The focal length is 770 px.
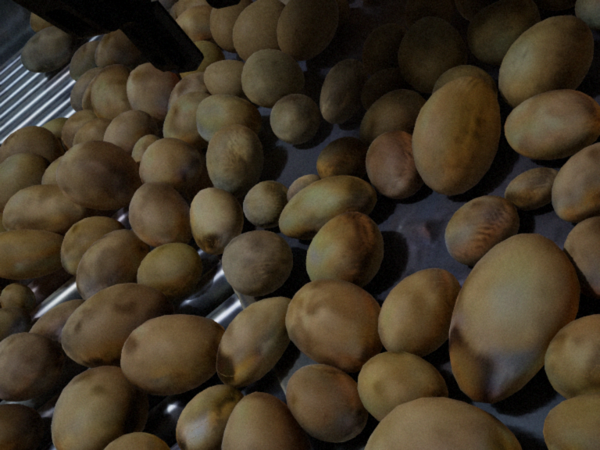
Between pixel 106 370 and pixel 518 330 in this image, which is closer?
pixel 518 330

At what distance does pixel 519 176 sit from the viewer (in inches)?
12.96

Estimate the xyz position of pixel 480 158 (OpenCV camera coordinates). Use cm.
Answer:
(8.2, -3.0, 34.8)

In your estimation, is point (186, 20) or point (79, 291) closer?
point (79, 291)

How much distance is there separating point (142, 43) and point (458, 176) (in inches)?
6.16

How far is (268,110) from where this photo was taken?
512 mm

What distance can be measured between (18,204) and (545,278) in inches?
14.71

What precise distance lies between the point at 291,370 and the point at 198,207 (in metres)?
0.123

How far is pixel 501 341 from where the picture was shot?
26.9cm

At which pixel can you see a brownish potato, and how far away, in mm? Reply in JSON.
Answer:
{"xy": [181, 362], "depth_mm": 354}

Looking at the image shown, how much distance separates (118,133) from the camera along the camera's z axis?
0.538 metres

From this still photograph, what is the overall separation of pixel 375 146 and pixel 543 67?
8.6 centimetres

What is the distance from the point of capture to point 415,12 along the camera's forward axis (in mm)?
438

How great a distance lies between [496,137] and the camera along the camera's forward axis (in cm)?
35.6

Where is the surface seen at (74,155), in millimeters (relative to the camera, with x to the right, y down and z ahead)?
(-139, -43, 477)

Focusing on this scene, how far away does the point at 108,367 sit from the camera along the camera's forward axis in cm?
38.7

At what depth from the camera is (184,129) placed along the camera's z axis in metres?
0.501

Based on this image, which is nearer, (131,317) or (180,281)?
(131,317)
